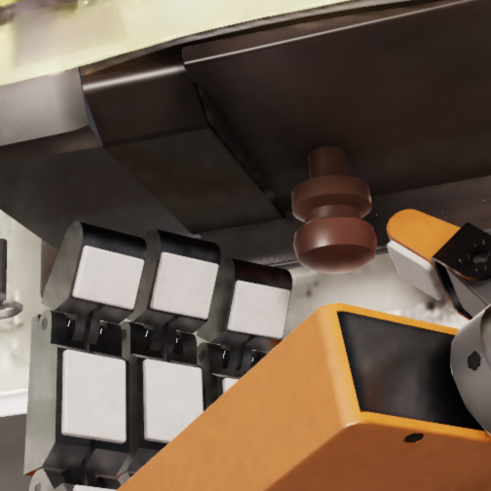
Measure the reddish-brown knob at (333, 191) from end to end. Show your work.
True size: about 5.2 cm
Edges: (332, 146), (336, 273)
Size in the image = sqrt((336 - 332)^2 + (273 - 146)^2) = 127 px
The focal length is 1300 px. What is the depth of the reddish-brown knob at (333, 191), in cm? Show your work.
Distance from the camera = focal length * true size / size in the image = 1300 * 5.2 / 127 = 53.2 cm
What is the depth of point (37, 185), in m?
0.538
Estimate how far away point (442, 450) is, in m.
0.342
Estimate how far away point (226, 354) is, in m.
0.542
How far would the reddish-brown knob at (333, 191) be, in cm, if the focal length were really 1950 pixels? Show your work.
Distance from the camera = focal length * true size / size in the image = 1950 * 5.2 / 127 = 79.8 cm
